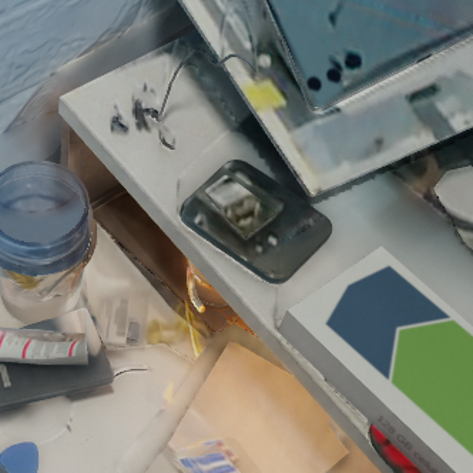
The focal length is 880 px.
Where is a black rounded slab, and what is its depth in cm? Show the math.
Pixel: (257, 224)
Edges: (202, 183), (310, 259)
Span in pixels = sqrt((310 - 202)^2 + (259 - 183)^2) = 132 px
True span ≈ 8.6 cm
Distance from the camera = focal length * true span / span in pixels = 880 * 8.6 / 132 = 57.3 cm
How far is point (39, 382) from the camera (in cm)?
64.4
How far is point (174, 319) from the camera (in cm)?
69.4
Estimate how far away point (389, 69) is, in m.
0.612
